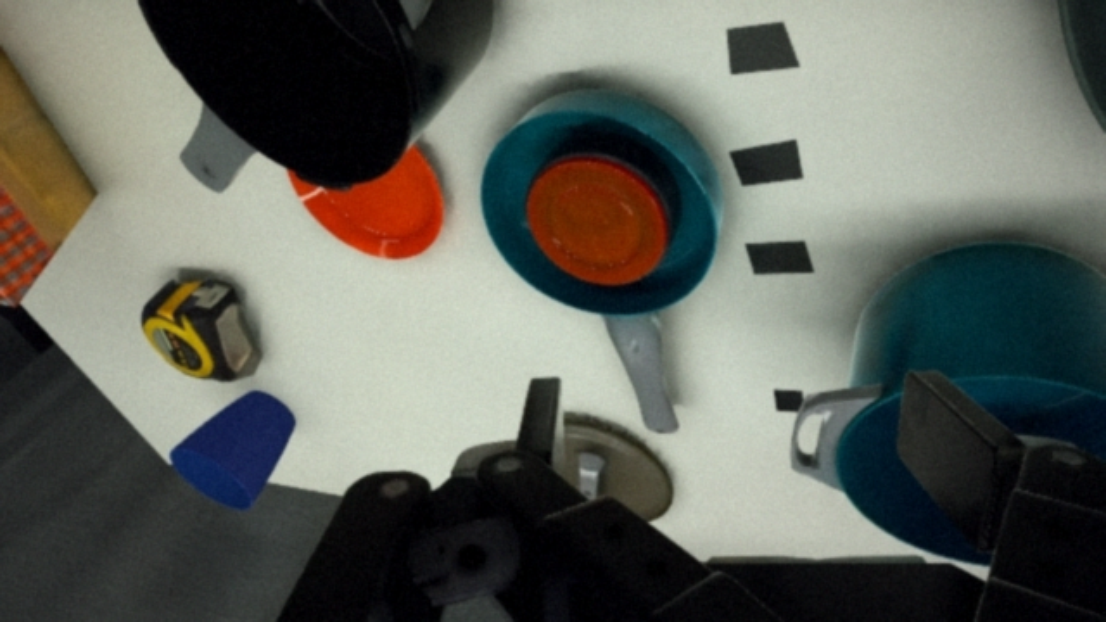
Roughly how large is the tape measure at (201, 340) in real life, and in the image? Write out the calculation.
Real size: about 8.0 cm
Endpoints: (178, 281), (218, 381)
Apparent size = sqrt((218 - 178)^2 + (381 - 281)^2) = 108 px
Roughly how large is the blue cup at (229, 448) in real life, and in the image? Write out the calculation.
Real size: about 10.0 cm
Endpoints: (202, 493), (265, 392)
Apparent size = sqrt((265 - 202)^2 + (493 - 392)^2) = 119 px
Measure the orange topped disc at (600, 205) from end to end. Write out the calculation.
Real size: about 7.0 cm
Endpoints: (534, 172), (672, 241)
Apparent size = sqrt((672 - 534)^2 + (241 - 172)^2) = 154 px
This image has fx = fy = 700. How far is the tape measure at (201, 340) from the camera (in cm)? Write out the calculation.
Distance = focal length * real size / apparent size = 700 * 8.0 / 108 = 51.9 cm
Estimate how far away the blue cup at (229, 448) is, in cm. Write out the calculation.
Distance = focal length * real size / apparent size = 700 * 10.0 / 119 = 58.8 cm
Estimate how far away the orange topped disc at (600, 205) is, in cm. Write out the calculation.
Distance = focal length * real size / apparent size = 700 * 7.0 / 154 = 31.8 cm
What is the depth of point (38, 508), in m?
1.37
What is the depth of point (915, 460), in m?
0.15
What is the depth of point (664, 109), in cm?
30.1
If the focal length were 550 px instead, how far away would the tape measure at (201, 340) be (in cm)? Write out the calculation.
Distance = focal length * real size / apparent size = 550 * 8.0 / 108 = 40.7 cm
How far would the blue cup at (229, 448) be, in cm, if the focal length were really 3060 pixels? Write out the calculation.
Distance = focal length * real size / apparent size = 3060 * 10.0 / 119 = 257.1 cm
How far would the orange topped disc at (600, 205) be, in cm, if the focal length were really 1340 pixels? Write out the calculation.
Distance = focal length * real size / apparent size = 1340 * 7.0 / 154 = 60.9 cm
